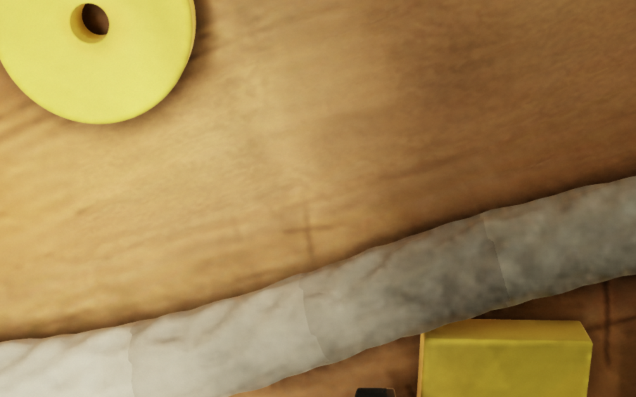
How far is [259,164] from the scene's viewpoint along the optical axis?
0.17 m

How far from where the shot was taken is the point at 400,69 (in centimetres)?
16.0

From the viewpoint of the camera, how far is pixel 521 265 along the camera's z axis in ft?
0.50

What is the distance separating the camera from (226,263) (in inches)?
6.80

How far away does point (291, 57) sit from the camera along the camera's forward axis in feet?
0.53

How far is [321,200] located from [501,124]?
37mm

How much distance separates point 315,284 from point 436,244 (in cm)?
2.4

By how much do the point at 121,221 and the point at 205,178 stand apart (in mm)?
19

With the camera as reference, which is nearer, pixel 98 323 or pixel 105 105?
pixel 105 105

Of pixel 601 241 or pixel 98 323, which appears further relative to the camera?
pixel 98 323

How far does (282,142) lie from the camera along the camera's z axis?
16.5 centimetres

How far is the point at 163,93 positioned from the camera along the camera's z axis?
15.4 cm

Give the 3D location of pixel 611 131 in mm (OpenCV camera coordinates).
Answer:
(55, -13, 162)

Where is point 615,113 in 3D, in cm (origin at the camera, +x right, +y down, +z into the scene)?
(5.6, -1.6, 16.1)

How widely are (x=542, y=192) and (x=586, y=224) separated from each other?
1.5 cm

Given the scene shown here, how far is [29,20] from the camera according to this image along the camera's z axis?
151 mm
